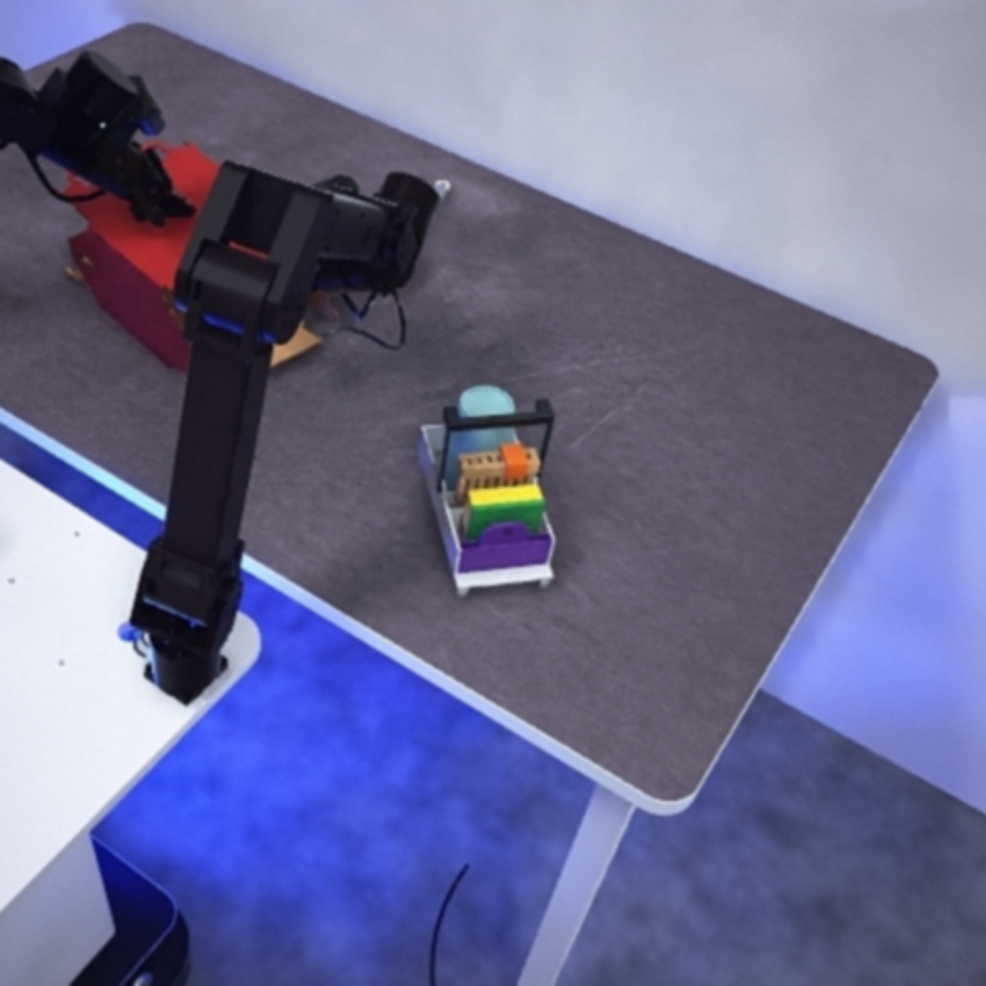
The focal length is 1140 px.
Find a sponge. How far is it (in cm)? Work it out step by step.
Pixel: (502, 506)
Edges: (462, 516), (544, 508)
Span in pixels = sqrt((544 - 462)^2 + (516 - 508)^2) = 82 px
Real span ≈ 7.9 cm
Depth = focal length * real span / span in pixels = 1140 * 7.9 / 82 = 109.8 cm
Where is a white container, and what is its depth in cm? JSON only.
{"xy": [479, 567], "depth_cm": 112.1}
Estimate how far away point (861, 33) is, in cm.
129.2
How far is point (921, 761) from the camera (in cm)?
190.0
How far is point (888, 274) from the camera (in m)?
1.44
